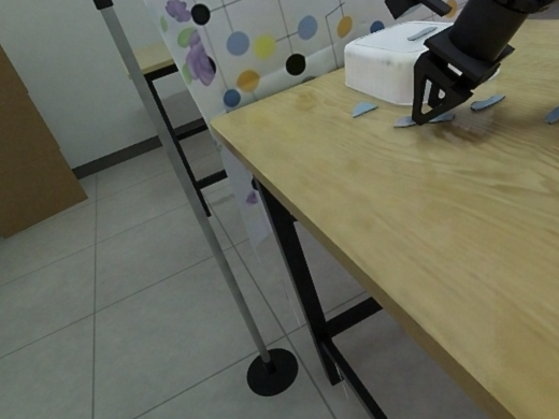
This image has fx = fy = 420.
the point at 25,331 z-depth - 174.2 cm.
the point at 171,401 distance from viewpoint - 123.2 cm.
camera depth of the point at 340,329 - 105.2 cm.
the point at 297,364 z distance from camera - 119.0 cm.
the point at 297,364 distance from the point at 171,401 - 37.7 cm.
